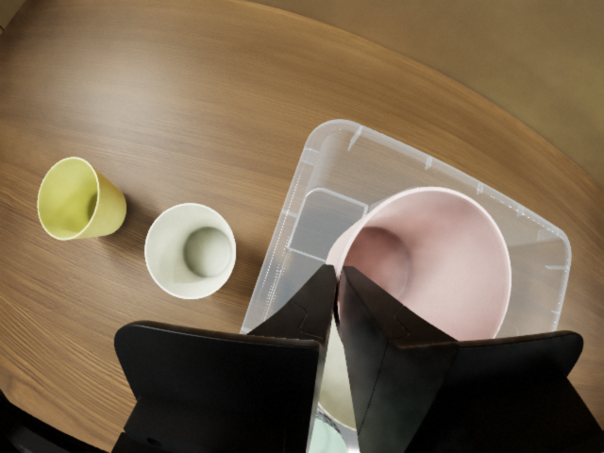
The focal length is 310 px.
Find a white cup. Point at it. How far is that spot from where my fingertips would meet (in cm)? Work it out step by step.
Where the fingertips would meet: at (334, 278), depth ~ 10.9 cm
White cup: at (201, 266), depth ~ 31.0 cm
Forward = object depth - fingertip depth = 31.0 - 10.9 = 20.1 cm
Right of the fingertips ~ -11.7 cm
Down from the fingertips ~ 2.3 cm
Straight-line distance = sqrt(forward**2 + right**2 + down**2) = sqrt(20.1**2 + (-11.7)**2 + 2.3**2) = 23.4 cm
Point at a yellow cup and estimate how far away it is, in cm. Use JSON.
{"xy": [89, 198], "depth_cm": 29.7}
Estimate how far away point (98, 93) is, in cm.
31.5
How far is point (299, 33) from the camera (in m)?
0.353
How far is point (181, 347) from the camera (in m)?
0.035
